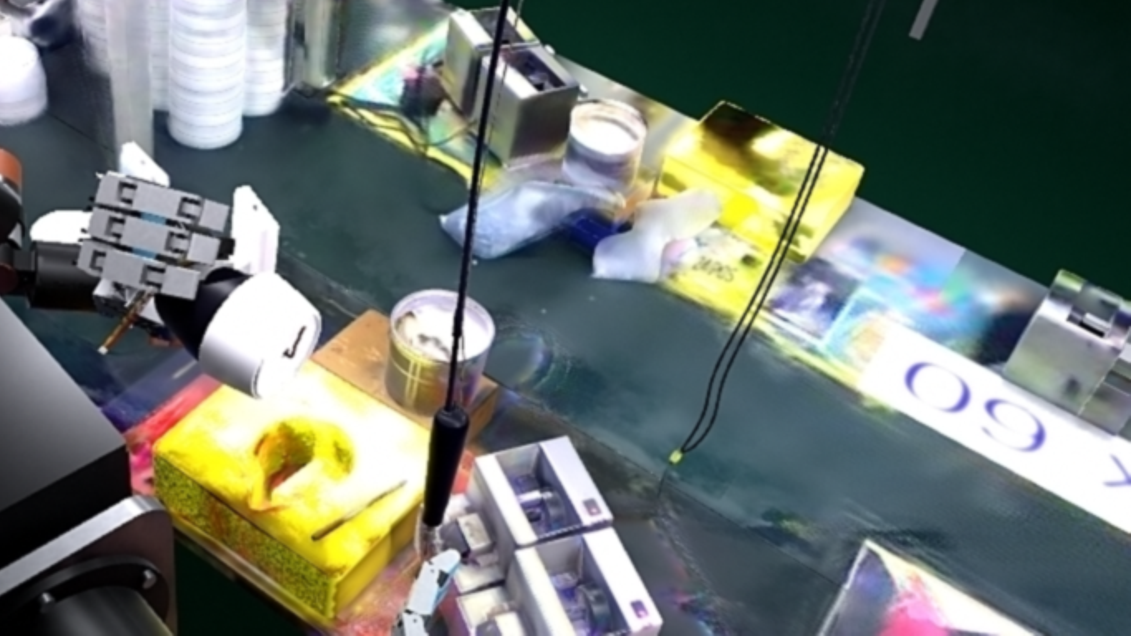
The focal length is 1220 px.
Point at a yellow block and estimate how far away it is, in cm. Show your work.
Position in the image: (219, 467)
Opposite edges: (204, 400), (405, 544)
Apparent size = sqrt((405 - 204)^2 + (544 - 400)^2) = 247 px
True size ≈ 29.6 cm
Distance = focal length * true size / apparent size = 1220 * 29.6 / 247 = 146.2 cm
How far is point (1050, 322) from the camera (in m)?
1.732
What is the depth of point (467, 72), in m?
2.099
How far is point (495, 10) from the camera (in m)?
2.158
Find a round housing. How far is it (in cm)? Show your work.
Position in the image: (277, 328)
Opposite edges: (198, 361), (282, 278)
Apparent size = sqrt((282 - 198)^2 + (361 - 278)^2) = 118 px
True size ≈ 10.5 cm
Distance = focal length * true size / apparent size = 1220 * 10.5 / 118 = 108.6 cm
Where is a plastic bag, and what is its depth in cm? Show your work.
Position in the image: (688, 216)
Opposite edges: (610, 278), (701, 187)
Apparent size = sqrt((701 - 610)^2 + (278 - 187)^2) = 129 px
True size ≈ 19.9 cm
Distance = focal length * true size / apparent size = 1220 * 19.9 / 129 = 188.2 cm
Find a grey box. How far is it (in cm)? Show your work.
Position in the image: (1080, 317)
Opposite edges: (1059, 407), (1116, 294)
Apparent size = sqrt((1116 - 1059)^2 + (407 - 294)^2) = 127 px
True size ≈ 18.5 cm
Distance = focal length * true size / apparent size = 1220 * 18.5 / 127 = 177.7 cm
